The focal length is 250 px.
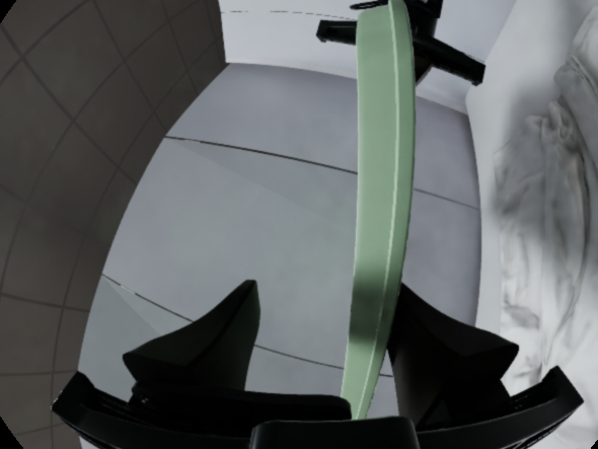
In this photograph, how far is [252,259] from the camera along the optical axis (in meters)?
0.484

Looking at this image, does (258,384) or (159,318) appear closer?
(258,384)

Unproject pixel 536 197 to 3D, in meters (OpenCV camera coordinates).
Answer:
(0.408, -0.045, 0.292)

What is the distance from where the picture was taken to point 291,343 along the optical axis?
0.428 metres

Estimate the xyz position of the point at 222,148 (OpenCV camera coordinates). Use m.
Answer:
(-0.190, -0.187, 0.582)

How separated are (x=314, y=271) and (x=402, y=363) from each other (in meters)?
0.397

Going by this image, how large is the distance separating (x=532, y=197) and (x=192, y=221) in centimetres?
67.9

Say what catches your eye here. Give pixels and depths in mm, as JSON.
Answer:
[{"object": "green tray", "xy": [370, 337], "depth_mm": 87}]

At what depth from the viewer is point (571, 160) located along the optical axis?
0.197 metres

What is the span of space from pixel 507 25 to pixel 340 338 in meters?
0.873

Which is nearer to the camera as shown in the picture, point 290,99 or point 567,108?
point 567,108

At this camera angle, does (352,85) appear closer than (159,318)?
No

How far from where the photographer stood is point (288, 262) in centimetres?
48.0

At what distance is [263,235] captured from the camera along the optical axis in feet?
1.640

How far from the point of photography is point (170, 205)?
53.4cm

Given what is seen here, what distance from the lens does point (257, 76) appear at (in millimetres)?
737

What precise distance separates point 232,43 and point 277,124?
41.2 centimetres

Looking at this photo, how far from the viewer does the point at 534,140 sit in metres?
0.293
